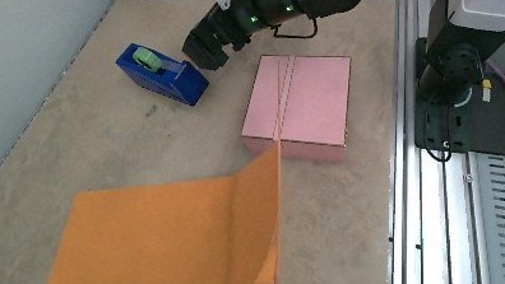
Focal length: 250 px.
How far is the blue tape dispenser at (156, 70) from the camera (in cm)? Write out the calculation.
Actual span ≈ 16.2 cm
Opposite edges: (119, 57), (205, 89)
Span in the image = sqrt((205 - 119)^2 + (89 - 57)^2) = 92 px
Depth = focal length * actual span / span in the image = 250 * 16.2 / 92 = 44.0 cm
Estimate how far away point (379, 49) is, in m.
0.451
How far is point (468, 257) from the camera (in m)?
0.296
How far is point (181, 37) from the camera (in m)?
0.556
